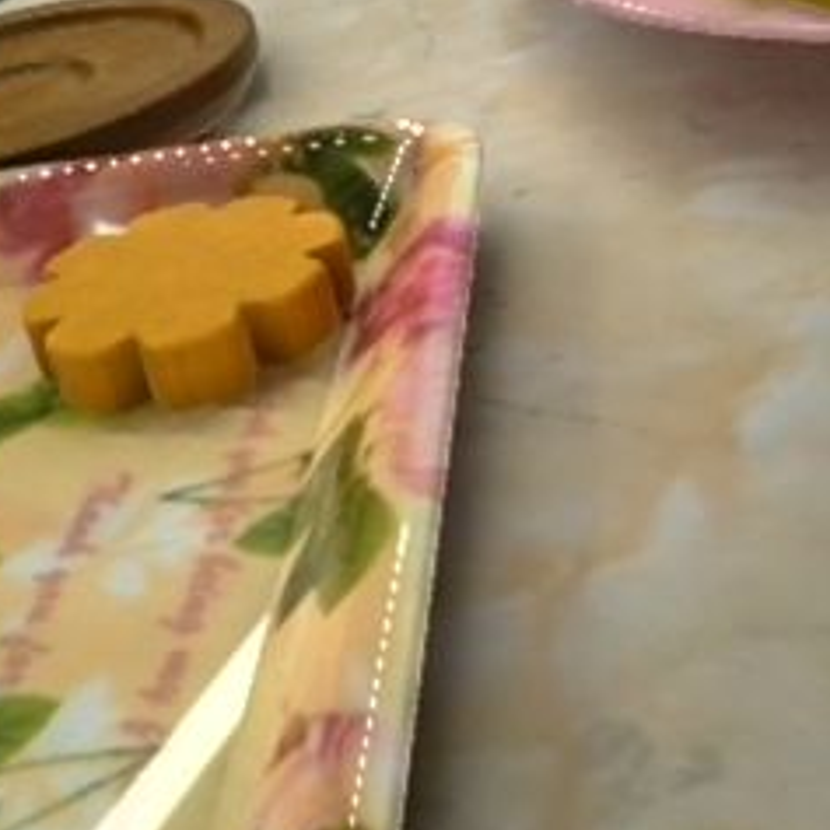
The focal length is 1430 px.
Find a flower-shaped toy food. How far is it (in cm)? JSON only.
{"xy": [271, 278], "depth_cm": 18.4}
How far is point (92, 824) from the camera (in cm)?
12.1
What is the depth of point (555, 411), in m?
0.17
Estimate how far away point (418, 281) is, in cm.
17.3
